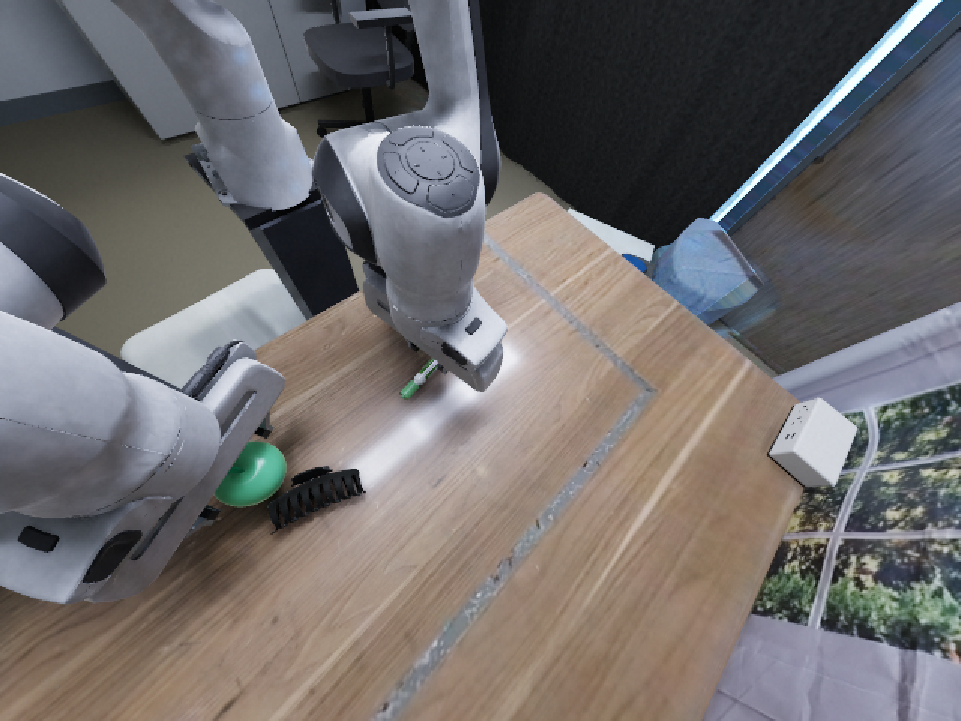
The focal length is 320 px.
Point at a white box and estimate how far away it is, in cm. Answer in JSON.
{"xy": [825, 449], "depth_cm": 49.0}
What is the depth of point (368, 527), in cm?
39.7
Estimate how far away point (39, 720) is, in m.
0.294
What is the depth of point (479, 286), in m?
0.584
